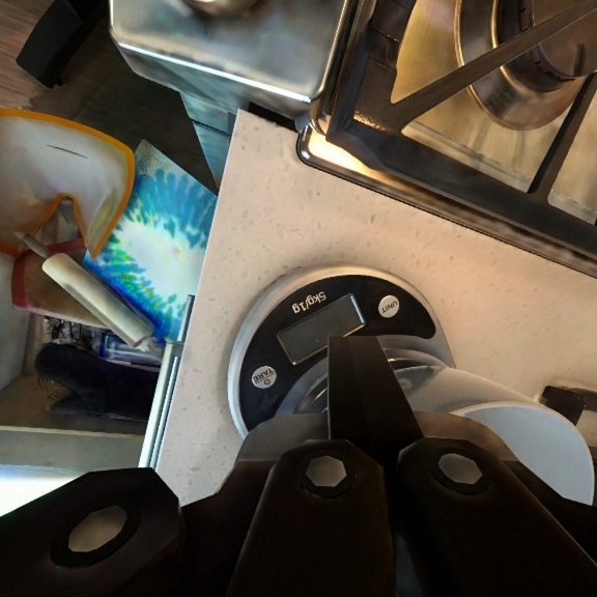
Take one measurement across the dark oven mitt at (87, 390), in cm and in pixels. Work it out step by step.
True size ~ 14.7 cm
Opposite edges: (82, 413), (95, 356)
Size in pixels = sqrt((95 - 82)**2 + (413 - 356)**2) = 58 px
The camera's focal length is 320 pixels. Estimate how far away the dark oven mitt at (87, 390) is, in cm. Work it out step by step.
Depth = focal length * true size / size in pixels = 320 * 14.7 / 58 = 81.1 cm
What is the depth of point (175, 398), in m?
0.206
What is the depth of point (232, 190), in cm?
18.4
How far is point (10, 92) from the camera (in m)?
0.805
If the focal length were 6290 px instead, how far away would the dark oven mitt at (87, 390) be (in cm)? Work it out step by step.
Depth = focal length * true size / size in pixels = 6290 * 14.7 / 58 = 1594.2 cm
